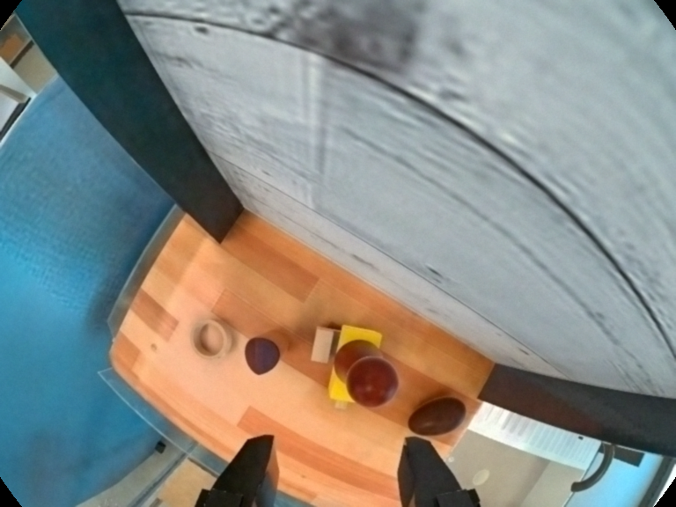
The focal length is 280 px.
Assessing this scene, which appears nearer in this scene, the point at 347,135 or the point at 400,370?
the point at 347,135

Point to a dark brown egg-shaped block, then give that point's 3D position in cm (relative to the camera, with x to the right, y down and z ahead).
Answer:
(434, 424), at (8.9, 15.9, 21.5)

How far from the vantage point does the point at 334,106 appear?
6.6cm

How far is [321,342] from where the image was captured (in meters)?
0.229

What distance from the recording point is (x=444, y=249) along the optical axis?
0.348 ft

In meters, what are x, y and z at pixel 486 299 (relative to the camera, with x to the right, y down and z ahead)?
(0.075, 0.023, 0.126)

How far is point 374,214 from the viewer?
11.6 cm

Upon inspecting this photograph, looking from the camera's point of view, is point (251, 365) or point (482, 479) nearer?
point (251, 365)

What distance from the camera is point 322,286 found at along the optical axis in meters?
0.270

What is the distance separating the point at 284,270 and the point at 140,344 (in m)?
0.187

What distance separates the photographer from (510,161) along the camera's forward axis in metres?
0.049

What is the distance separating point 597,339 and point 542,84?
0.116m

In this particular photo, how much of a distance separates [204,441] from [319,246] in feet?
0.800

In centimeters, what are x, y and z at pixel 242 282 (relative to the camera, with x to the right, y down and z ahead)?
(-9.5, 2.8, 26.5)

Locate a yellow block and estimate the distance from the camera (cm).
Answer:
[352,335], 20.9 cm

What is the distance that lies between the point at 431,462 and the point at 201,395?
24.7 centimetres

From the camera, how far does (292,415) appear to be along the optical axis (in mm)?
243

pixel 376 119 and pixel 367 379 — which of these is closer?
pixel 376 119

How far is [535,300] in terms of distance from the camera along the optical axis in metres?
0.093

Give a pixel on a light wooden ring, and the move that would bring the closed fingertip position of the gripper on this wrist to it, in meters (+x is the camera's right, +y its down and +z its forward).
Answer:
[224, 349], offset (-0.106, 0.004, 0.134)
